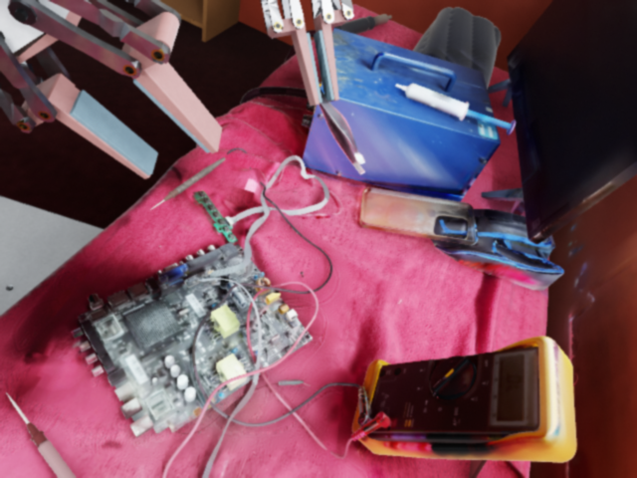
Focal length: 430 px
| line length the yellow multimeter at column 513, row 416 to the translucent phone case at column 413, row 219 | 339 mm |
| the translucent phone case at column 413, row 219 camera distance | 609 mm |
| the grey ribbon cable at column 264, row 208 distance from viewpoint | 560 mm |
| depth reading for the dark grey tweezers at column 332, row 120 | 380 mm |
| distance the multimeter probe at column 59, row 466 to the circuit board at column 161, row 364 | 107 mm |
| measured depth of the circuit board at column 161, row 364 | 406 mm |
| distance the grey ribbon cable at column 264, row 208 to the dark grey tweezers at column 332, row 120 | 209 mm |
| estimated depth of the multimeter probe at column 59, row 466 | 333 mm |
